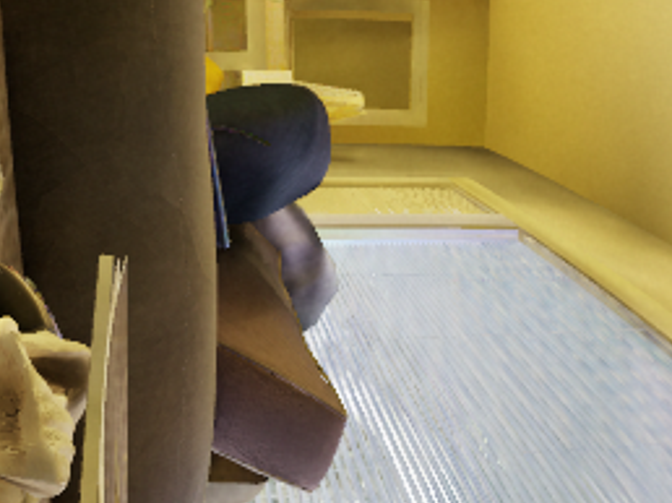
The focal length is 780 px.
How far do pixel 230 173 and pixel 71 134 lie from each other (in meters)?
0.288

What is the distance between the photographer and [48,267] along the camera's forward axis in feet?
1.929

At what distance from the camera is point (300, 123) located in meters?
0.874

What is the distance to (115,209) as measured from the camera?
0.583 metres

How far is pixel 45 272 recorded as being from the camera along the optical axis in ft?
1.935

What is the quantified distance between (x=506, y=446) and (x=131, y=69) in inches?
42.46

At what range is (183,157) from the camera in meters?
0.611

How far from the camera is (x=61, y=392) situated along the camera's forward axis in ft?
1.088

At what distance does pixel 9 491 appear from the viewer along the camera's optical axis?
316mm

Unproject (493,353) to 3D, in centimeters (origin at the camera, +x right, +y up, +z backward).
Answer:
(38.0, -23.1, -183.1)

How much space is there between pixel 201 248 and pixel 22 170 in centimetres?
16.5

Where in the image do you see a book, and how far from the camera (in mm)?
(102, 496), 129 mm

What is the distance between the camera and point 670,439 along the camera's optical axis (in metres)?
1.469

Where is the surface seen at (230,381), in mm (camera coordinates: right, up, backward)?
(-110, -137, -802)
